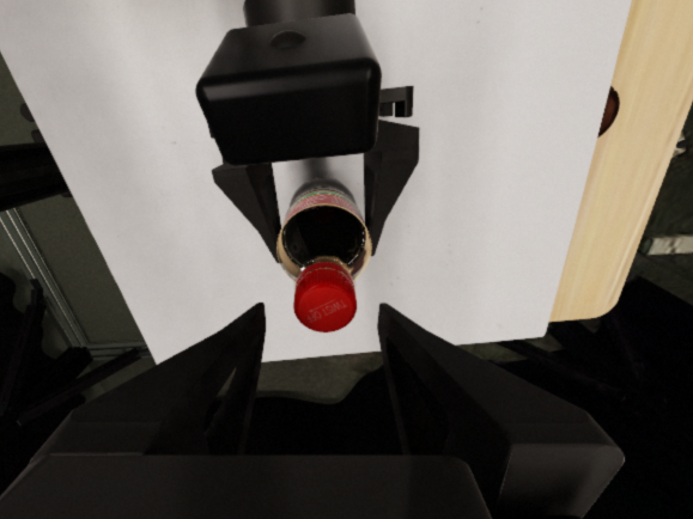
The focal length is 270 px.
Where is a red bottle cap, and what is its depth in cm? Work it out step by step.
Position in the image: (317, 288)
Edge pixels: (324, 268), (324, 332)
Size in pixels = 332 - 268 = 64 px
Physical size ≈ 3.1 cm
Depth = focal length × physical size / size in pixels = 270 × 3.1 / 64 = 13.1 cm
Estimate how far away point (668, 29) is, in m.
0.231
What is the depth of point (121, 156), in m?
0.258
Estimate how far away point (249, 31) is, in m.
0.078
